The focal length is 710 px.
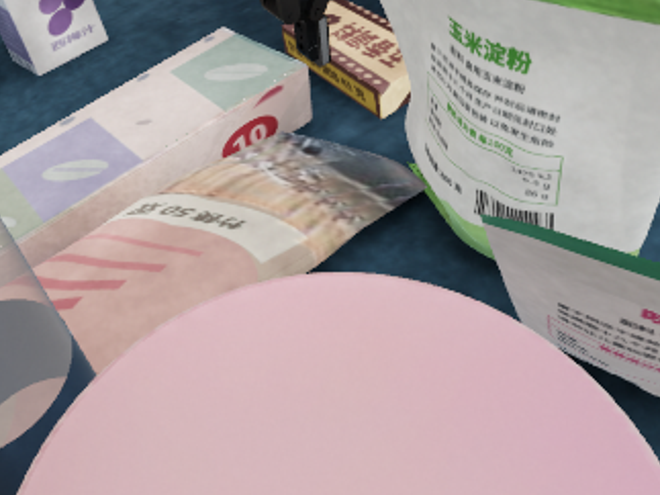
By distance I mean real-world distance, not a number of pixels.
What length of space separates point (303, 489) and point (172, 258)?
0.27 meters

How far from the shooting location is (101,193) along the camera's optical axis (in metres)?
0.36

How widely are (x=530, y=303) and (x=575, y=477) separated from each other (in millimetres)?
182

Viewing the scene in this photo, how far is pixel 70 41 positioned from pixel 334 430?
515 mm

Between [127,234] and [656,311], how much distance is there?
0.24m

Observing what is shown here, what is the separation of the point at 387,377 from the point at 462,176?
23.3 centimetres

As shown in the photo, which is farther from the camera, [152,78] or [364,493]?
[152,78]

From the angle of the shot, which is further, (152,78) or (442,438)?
(152,78)

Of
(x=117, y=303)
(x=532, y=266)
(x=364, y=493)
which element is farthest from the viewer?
(x=117, y=303)

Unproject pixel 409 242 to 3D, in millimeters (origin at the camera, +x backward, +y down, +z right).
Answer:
(-372, -3, 40)

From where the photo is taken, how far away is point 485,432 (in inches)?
3.19

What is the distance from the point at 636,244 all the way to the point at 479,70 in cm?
9.6

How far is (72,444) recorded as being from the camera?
0.08m

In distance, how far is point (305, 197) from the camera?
0.37 metres

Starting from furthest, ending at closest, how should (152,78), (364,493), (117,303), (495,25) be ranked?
(152,78) > (117,303) > (495,25) > (364,493)

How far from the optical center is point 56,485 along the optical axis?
8.1 cm

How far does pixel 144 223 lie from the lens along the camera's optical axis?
13.85 inches

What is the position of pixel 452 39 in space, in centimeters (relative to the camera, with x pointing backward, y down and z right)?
(-27.7, -8.0, 4.7)

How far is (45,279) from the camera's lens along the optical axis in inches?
13.09

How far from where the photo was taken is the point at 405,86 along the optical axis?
1.432 ft

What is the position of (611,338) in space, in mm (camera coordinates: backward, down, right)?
(-237, 28, 87)

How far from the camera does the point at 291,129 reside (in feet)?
1.43

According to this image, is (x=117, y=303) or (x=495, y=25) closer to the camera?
(x=495, y=25)
